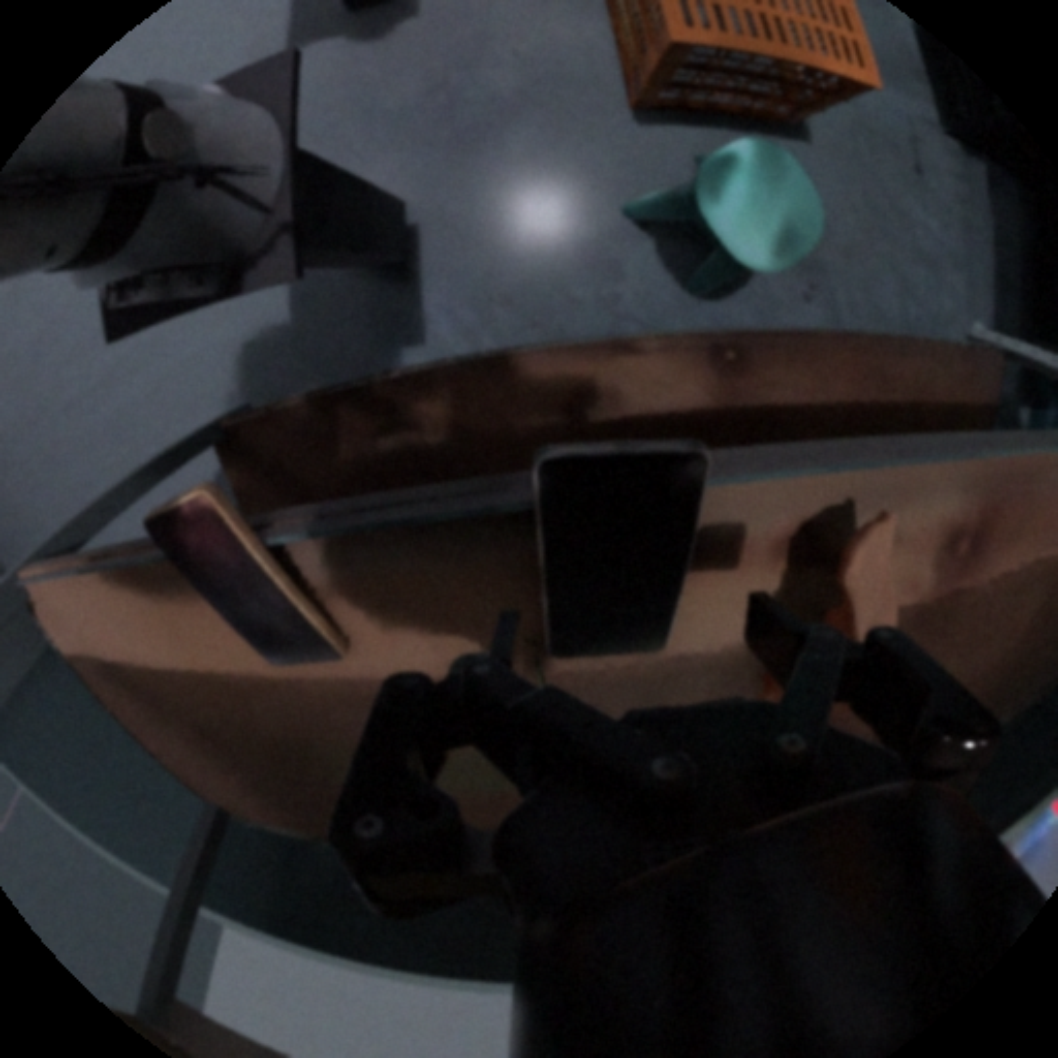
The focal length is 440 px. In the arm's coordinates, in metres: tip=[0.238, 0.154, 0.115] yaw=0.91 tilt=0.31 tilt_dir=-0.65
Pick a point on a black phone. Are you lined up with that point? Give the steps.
Black phone: pixel (618, 585)
Going straight down, the gripper lands at: (618, 552)
Offset right in the picture ≈ 0.001 m
Offset up in the picture ≈ -0.023 m
Picture right, in the arm's axes = (cos(yaw), sin(yaw)) = (cos(0.91), sin(0.91)) = (0.614, 0.790)
Picture up, in the arm's axes = (-sin(yaw), cos(yaw)) = (-0.790, 0.614)
Move = offset right * picture right + offset up * picture up = 0.001 * (0.614, 0.790) + (-0.023) * (-0.790, 0.614) = (0.019, -0.013) m
Target = tip + move = (0.238, 0.154) + (0.019, -0.013) = (0.257, 0.141) m
Distance to move = sqrt(0.019^2 + (-0.013)^2) = 0.023 m
Lined up (within 0.02 m)? 0.023 >= 0.02, so no
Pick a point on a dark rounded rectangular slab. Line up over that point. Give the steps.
Dark rounded rectangular slab: pixel (178, 525)
Going straight down, the gripper lands at: (618, 552)
Offset right in the picture ≈ -0.231 m
Offset up in the picture ≈ 0.037 m
Picture right, in the arm's axes = (cos(yaw), sin(yaw)) = (cos(0.91), sin(0.91)) = (0.614, 0.790)
Picture up, in the arm's axes = (-sin(yaw), cos(yaw)) = (-0.790, 0.614)
Move = offset right * picture right + offset up * picture up = -0.231 * (0.614, 0.790) + 0.037 * (-0.790, 0.614) = (-0.171, -0.160) m
Target = tip + move = (0.238, 0.154) + (-0.171, -0.160) = (0.067, -0.006) m
Distance to move = sqrt((-0.171)^2 + (-0.160)^2) = 0.234 m
Lined up before moving (within 0.02 m)? 0.234 >= 0.02, so no
